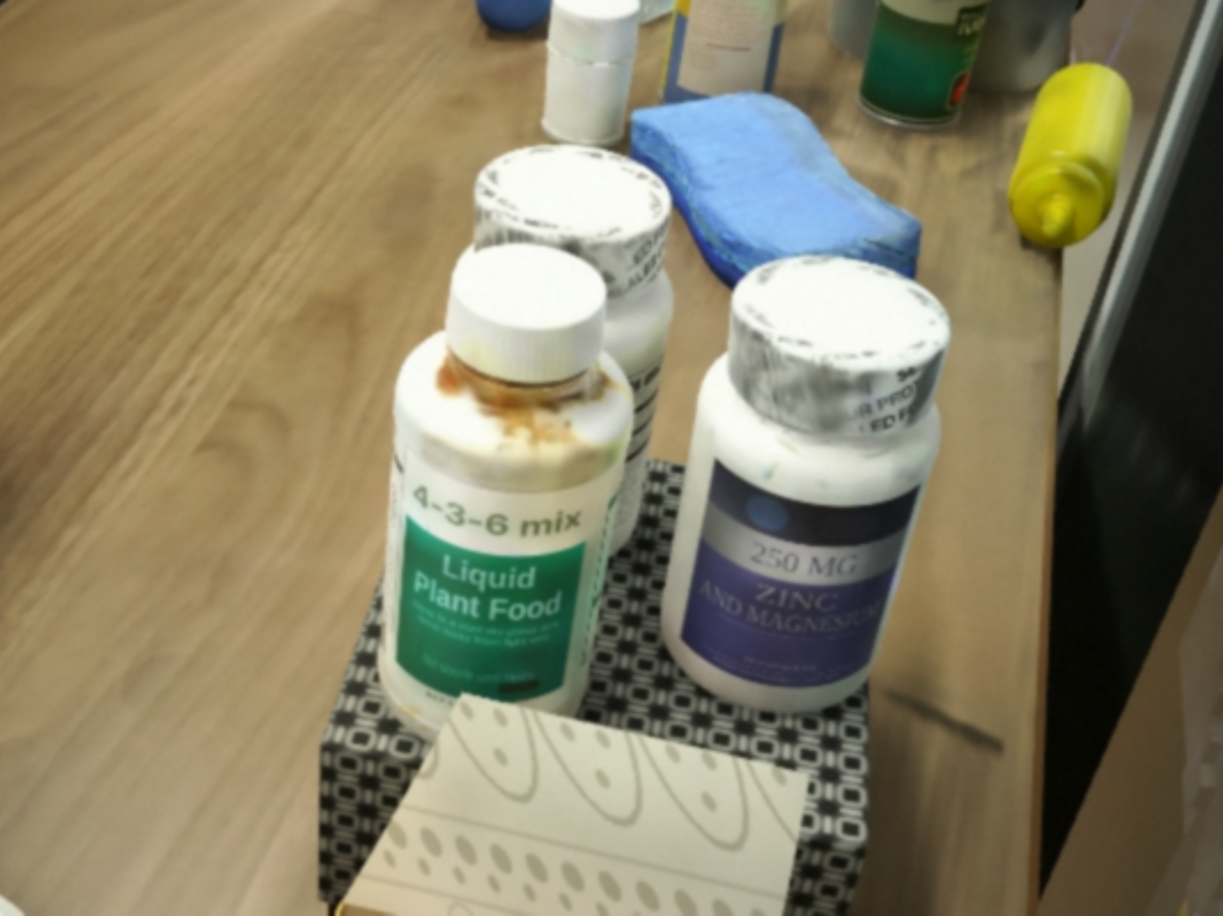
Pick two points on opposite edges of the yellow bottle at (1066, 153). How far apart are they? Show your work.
Actual size ~ 3.7 cm
Opposite edges: (1023, 140), (1119, 170)
Size in pixels = sqrt((1119 - 1023)**2 + (170 - 140)**2) = 101 px
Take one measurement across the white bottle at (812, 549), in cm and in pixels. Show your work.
Actual size ~ 4.5 cm
Opposite edges: (677, 516), (901, 571)
Size in pixels = sqrt((901 - 677)**2 + (571 - 516)**2) = 231 px
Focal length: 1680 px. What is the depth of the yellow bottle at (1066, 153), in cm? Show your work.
Depth = focal length * actual size / size in pixels = 1680 * 3.7 / 101 = 61.5 cm
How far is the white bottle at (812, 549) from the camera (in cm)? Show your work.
Depth = focal length * actual size / size in pixels = 1680 * 4.5 / 231 = 32.7 cm
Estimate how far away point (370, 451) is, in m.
0.50
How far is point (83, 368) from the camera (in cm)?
51.9
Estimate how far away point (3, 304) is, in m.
0.54
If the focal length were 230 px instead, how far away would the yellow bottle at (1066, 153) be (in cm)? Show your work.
Depth = focal length * actual size / size in pixels = 230 * 3.7 / 101 = 8.4 cm
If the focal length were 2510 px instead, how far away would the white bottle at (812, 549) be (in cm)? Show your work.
Depth = focal length * actual size / size in pixels = 2510 * 4.5 / 231 = 48.9 cm
